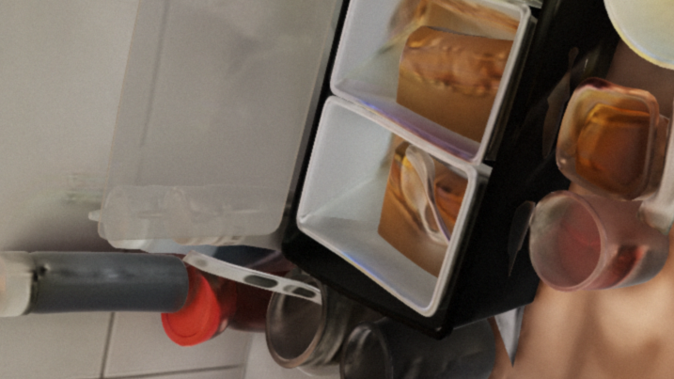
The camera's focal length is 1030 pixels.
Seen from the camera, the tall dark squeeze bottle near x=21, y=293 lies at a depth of 26.8 inches.
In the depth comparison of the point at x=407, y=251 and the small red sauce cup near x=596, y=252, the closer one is the small red sauce cup near x=596, y=252.
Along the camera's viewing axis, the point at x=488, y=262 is 23.2 inches out.
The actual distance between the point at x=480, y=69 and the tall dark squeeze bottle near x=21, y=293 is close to 13.2 inches.
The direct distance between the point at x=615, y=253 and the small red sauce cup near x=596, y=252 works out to 0.9 inches.
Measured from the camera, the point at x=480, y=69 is 23.1 inches away.
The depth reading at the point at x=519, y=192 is 23.1 inches.
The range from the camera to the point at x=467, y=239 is 22.6 inches.
